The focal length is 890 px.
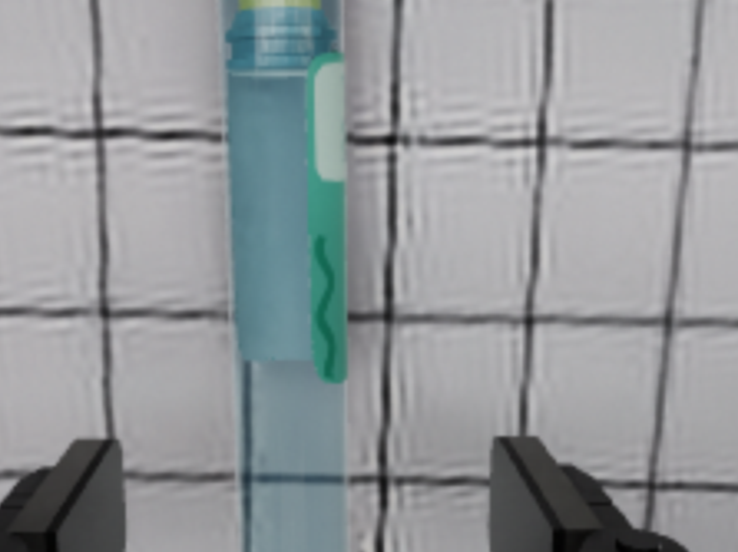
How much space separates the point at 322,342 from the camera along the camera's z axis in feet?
0.708

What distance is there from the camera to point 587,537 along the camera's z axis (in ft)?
0.359

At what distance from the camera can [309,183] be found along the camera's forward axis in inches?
8.17

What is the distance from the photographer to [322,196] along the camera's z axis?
0.210m

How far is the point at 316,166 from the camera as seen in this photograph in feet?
0.682

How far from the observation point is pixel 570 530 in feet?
0.372

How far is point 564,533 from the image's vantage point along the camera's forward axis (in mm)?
113

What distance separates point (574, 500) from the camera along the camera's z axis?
12.2 cm

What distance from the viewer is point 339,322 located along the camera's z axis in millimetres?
220
